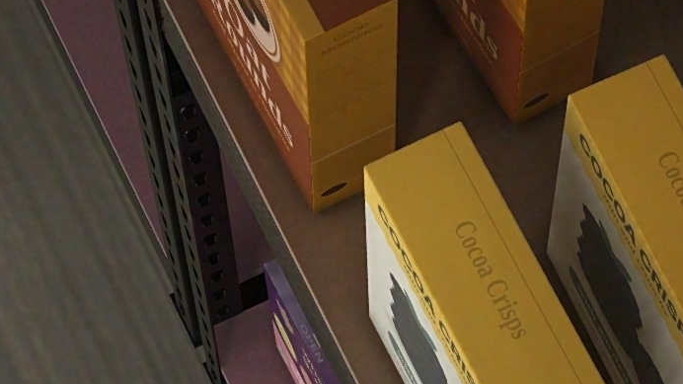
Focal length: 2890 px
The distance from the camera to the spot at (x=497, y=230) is 1.23 metres.
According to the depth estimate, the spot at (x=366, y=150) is 1.40 metres from the camera.
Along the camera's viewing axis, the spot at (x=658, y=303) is 1.25 metres out.
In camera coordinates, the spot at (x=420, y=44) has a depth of 1.48 metres.
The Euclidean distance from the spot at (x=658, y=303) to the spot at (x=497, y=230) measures 0.08 metres.
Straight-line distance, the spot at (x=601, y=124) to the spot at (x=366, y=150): 0.18 metres.
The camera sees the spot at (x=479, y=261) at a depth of 1.22 metres.
